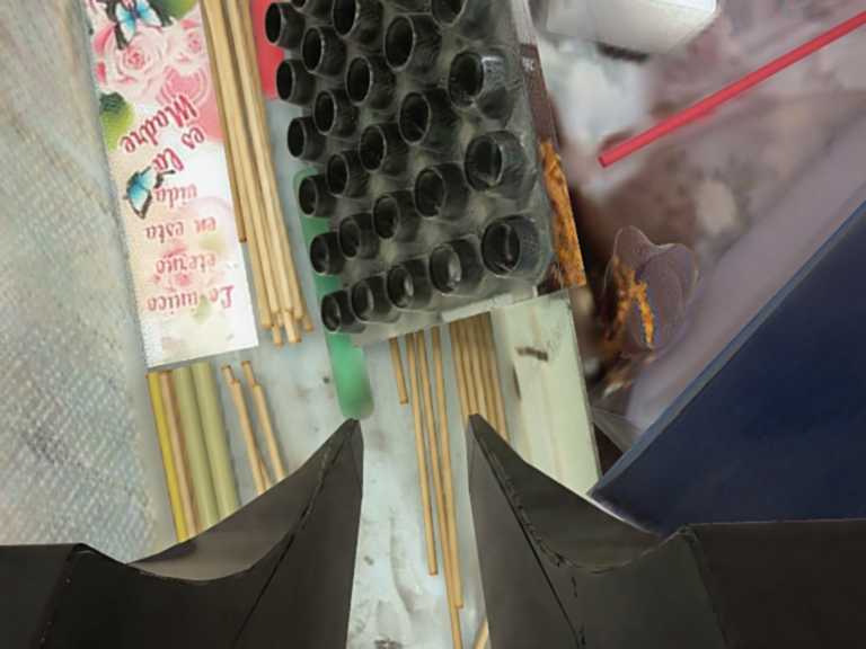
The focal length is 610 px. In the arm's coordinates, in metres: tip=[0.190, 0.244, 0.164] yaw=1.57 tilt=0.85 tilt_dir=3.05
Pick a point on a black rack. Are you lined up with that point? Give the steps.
Black rack: pixel (401, 178)
Where the gripper would land if lowered vertically: (392, 383)
Error right in the picture ≈ 0.003 m
Error up in the picture ≈ 0.068 m
Picture right, in the arm's axes = (cos(yaw), sin(yaw)) = (cos(1.57), sin(1.57)) = (0.001, 1.000)
Picture up, in the arm's axes = (-sin(yaw), cos(yaw)) = (-1.000, 0.001)
Move = error right × picture right + error up × picture up = 0.003 × (0.001, 1.000) + 0.068 × (-1.000, 0.001) = (-0.068, 0.003) m
Goal = tip + move = (0.190, 0.244) + (-0.068, 0.003) = (0.122, 0.247) m
Distance to move = √((-0.068)² + 0.003²) = 0.068 m
Lined up (within 0.02 m)? 0.068 ≥ 0.02, so no
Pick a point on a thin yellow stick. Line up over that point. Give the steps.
Thin yellow stick: pixel (179, 515)
Where the gripper would land if lowered vertically: (392, 383)
Error right in the picture ≈ -0.080 m
Error up in the picture ≈ -0.046 m
Picture right, in the arm's axes = (cos(yaw), sin(yaw)) = (cos(1.57), sin(1.57)) = (0.001, 1.000)
Picture up, in the arm's axes = (-sin(yaw), cos(yaw)) = (-1.000, 0.001)
Move = error right × picture right + error up × picture up = -0.080 × (0.001, 1.000) + (-0.046) × (-1.000, 0.001) = (0.046, -0.080) m
Goal = tip + move = (0.190, 0.244) + (0.046, -0.080) = (0.236, 0.164) m
Distance to move = √(0.046² + (-0.080)²) = 0.092 m
Lined up to begin with (within 0.02 m)? 0.092 ≥ 0.02, so no
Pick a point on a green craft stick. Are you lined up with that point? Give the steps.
Green craft stick: pixel (354, 406)
Where the gripper would land if lowered vertically: (392, 383)
Error right in the picture ≈ -0.015 m
Error up in the picture ≈ -0.008 m
Picture right, in the arm's axes = (cos(yaw), sin(yaw)) = (cos(1.57), sin(1.57)) = (0.001, 1.000)
Picture up, in the arm's axes = (-sin(yaw), cos(yaw)) = (-1.000, 0.001)
Move = error right × picture right + error up × picture up = -0.015 × (0.001, 1.000) + (-0.008) × (-1.000, 0.001) = (0.008, -0.015) m
Goal = tip + move = (0.190, 0.244) + (0.008, -0.015) = (0.198, 0.229) m
Distance to move = √(0.008² + (-0.015)²) = 0.017 m
Lined up (within 0.02 m)? 0.017 < 0.02, so yes
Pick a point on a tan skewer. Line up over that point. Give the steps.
Tan skewer: pixel (244, 70)
Where the gripper would land if lowered vertically: (392, 383)
Error right in the picture ≈ -0.052 m
Error up in the picture ≈ 0.118 m
Picture right, in the arm's axes = (cos(yaw), sin(yaw)) = (cos(1.57), sin(1.57)) = (0.001, 1.000)
Picture up, in the arm's axes = (-sin(yaw), cos(yaw)) = (-1.000, 0.001)
Move = error right × picture right + error up × picture up = -0.052 × (0.001, 1.000) + 0.118 × (-1.000, 0.001) = (-0.118, -0.052) m
Goal = tip + move = (0.190, 0.244) + (-0.118, -0.052) = (0.072, 0.192) m
Distance to move = √((-0.118)² + (-0.052)²) = 0.129 m
Lined up to begin with (within 0.02 m)? 0.129 ≥ 0.02, so no
